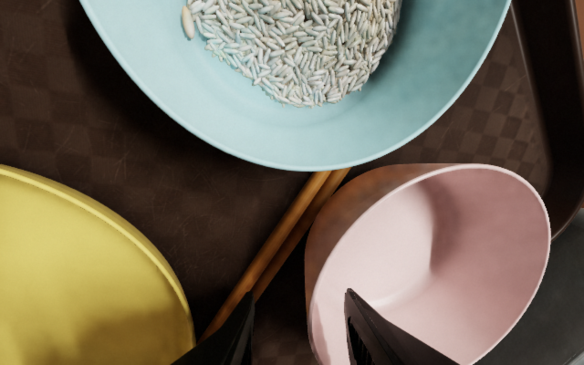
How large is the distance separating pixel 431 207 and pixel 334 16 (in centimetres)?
11.9

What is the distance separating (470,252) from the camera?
14.7cm

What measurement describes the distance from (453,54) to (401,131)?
34 mm

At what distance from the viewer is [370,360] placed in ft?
0.28

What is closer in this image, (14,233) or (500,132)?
(14,233)

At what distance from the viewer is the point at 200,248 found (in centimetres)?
12.9

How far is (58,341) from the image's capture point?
0.12 meters

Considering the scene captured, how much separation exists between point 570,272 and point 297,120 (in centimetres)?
20.6

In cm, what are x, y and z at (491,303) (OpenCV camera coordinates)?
(11.1, 6.7, 13.5)

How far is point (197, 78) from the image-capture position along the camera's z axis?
0.10 metres

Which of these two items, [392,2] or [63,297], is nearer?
[392,2]

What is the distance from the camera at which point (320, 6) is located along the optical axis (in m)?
0.09

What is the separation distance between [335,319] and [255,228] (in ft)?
0.23

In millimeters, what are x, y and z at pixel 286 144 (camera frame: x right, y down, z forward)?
(-2, -14, 91)

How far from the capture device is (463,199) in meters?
0.14

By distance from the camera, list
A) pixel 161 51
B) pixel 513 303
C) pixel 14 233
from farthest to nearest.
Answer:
1. pixel 513 303
2. pixel 14 233
3. pixel 161 51

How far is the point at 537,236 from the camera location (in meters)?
0.12
